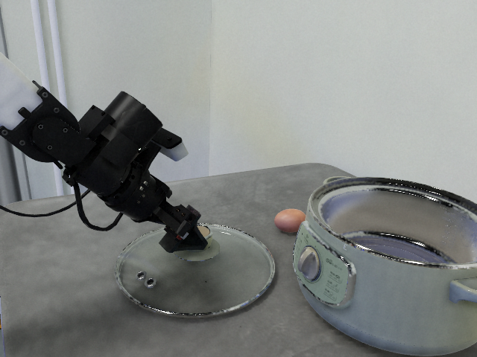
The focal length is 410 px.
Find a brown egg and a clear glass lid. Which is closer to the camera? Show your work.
Brown egg: at (291, 217), depth: about 70.9 cm
Clear glass lid: at (197, 289), depth: about 53.3 cm
Depths: 53.3 < 70.9
Closer: clear glass lid
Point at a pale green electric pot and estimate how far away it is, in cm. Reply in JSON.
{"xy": [353, 243], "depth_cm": 44.0}
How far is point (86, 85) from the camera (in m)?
1.39
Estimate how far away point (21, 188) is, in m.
1.38
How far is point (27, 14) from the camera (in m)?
1.23
